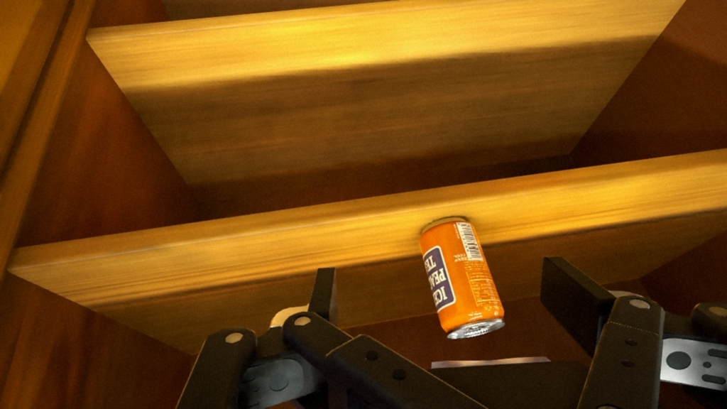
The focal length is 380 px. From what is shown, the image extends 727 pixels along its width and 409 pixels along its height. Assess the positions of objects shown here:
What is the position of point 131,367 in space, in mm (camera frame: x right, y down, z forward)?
(-294, 207, 483)

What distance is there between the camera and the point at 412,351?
675 mm

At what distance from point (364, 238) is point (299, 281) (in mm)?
120

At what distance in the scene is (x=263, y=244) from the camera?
359 millimetres

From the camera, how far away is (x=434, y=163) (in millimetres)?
848

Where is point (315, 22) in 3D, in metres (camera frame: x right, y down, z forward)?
(-0.065, -0.246, 0.513)

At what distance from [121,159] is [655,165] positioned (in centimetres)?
64.5

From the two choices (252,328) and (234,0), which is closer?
(252,328)

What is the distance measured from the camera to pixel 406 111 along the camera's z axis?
69.1cm

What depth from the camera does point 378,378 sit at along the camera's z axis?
0.08 meters

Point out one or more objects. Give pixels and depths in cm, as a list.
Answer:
- orange drink can (452, 264): 34.6 cm

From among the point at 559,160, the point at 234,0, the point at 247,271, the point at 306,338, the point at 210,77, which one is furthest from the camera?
the point at 559,160

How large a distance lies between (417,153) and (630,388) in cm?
74.8

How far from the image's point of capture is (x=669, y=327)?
0.11 meters

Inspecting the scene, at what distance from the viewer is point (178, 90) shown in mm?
570

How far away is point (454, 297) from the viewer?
33.4cm

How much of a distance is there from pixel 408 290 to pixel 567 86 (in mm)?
486
